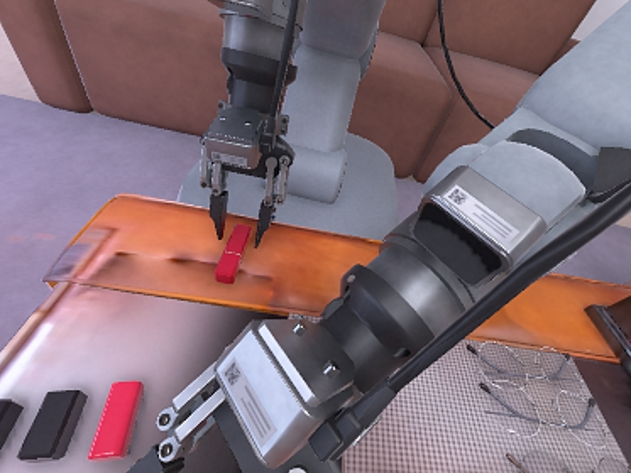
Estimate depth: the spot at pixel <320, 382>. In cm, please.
Around 10.4 cm
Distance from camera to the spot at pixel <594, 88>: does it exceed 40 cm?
No
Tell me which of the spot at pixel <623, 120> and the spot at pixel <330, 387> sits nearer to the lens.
The spot at pixel <330, 387>
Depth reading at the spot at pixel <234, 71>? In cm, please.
Around 24.3 cm
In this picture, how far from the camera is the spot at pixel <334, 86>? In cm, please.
Around 66.1 cm
